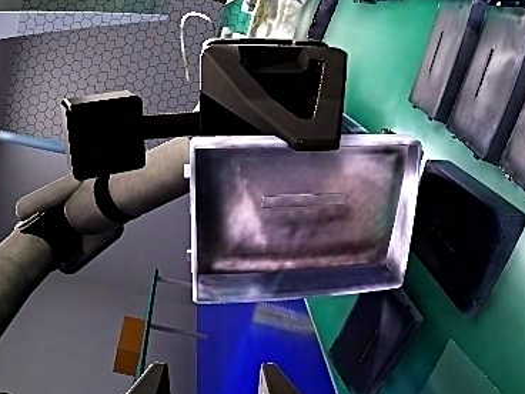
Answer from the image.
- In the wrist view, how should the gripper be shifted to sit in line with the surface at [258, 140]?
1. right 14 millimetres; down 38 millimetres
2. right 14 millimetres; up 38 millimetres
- 2
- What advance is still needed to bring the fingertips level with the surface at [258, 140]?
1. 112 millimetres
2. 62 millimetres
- 2
